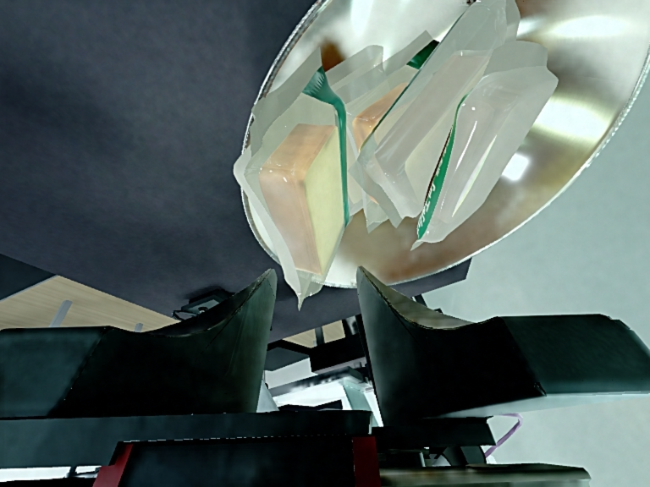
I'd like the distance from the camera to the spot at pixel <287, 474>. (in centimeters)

about 2.6 cm

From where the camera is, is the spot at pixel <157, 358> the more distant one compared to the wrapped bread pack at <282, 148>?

no

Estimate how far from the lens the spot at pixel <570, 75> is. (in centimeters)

about 17.8 cm

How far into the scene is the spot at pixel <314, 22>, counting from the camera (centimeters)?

about 13.0 cm

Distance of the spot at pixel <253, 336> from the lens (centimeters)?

about 10.6 cm

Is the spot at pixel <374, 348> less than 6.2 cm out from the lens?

no

